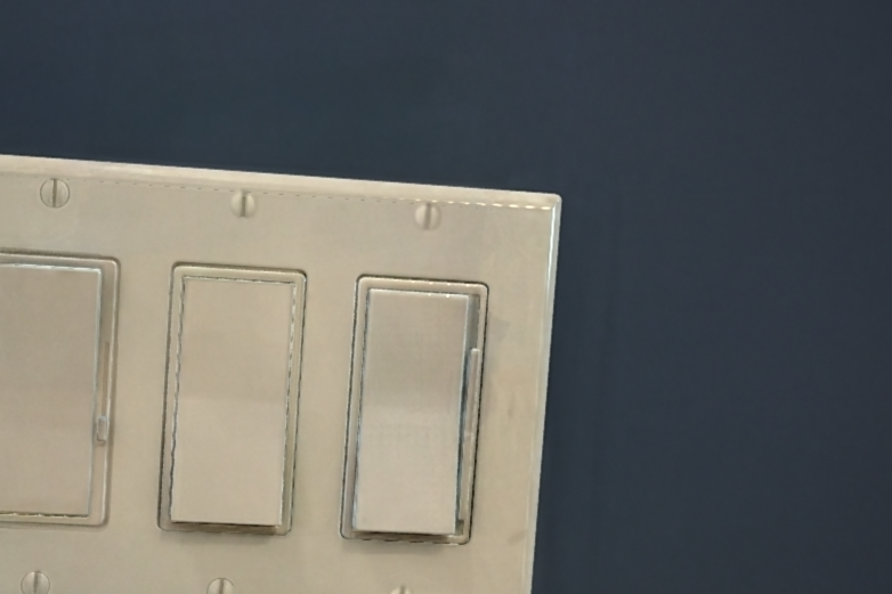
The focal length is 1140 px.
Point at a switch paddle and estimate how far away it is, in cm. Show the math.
Pixel: (419, 465)
Edge pixels: (403, 532), (417, 291)
Size in pixels = √((417 − 403)² + (532 − 291)²) = 241 px
Actual size ≈ 6.0 cm
Distance = focal length × actual size ÷ size in pixels = 1140 × 6.0 ÷ 241 = 28.4 cm
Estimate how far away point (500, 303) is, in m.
0.287
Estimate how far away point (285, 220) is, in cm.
28.1
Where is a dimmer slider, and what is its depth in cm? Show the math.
Pixel: (468, 401)
Edge pixels: (461, 519), (474, 348)
Size in pixels = √((474 − 461)² + (519 − 348)²) = 171 px
Actual size ≈ 4.3 cm
Distance = focal length × actual size ÷ size in pixels = 1140 × 4.3 ÷ 171 = 28.7 cm
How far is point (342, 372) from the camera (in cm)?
28.5
